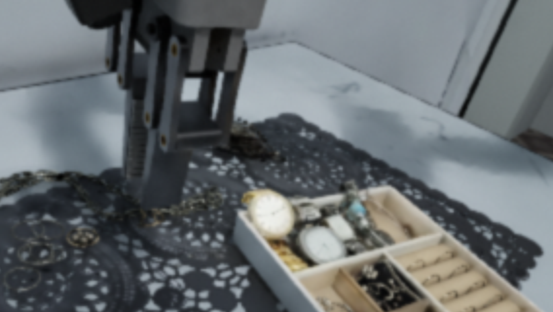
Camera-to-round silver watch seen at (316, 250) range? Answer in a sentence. The range from the camera to the round silver watch seen at (316, 250) is 0.364 m.
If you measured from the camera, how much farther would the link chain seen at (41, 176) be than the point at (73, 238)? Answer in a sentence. The depth offset of the link chain seen at (41, 176) relative to the point at (73, 238) is 0.060 m.
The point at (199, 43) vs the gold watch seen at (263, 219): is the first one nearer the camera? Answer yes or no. yes
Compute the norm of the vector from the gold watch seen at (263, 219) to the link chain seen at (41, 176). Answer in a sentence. distance from the gold watch seen at (263, 219) to the link chain seen at (41, 176) is roughly 0.179 m
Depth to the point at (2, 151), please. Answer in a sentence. Relative to the camera, the point at (2, 151) sits at a depth of 0.421 m.
